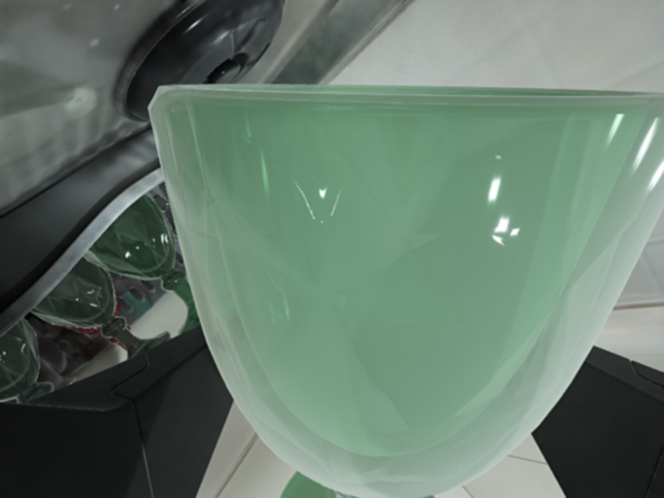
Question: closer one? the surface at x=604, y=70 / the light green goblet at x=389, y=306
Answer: The light green goblet at x=389, y=306.

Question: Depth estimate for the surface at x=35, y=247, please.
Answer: Approx. 9.8 in.

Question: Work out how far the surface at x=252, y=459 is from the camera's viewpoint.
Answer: Approx. 22.9 in.

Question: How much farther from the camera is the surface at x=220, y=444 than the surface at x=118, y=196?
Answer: Approx. 11.3 in.

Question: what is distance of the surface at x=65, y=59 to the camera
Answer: Approx. 6.2 in.

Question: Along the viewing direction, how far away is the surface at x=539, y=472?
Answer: Approx. 25.3 in.

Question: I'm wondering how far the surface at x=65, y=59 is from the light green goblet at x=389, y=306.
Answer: Approx. 7.8 in.

